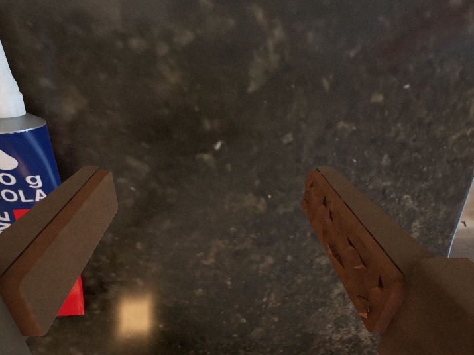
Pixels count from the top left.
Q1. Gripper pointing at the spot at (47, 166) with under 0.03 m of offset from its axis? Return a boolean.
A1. False

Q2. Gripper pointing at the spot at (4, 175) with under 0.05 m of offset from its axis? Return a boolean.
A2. False

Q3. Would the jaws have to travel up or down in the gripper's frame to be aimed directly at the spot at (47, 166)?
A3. Down

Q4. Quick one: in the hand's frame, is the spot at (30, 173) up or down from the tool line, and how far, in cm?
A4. 2.0 cm down

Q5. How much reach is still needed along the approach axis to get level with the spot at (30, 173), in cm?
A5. 4.9 cm

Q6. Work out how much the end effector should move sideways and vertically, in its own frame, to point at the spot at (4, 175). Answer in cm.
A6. 9.6 cm left / 2.0 cm down

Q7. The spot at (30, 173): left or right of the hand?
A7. Left

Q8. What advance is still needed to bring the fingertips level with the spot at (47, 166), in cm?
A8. 5.3 cm

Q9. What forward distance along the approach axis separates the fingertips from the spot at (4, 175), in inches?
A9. 1.9 in

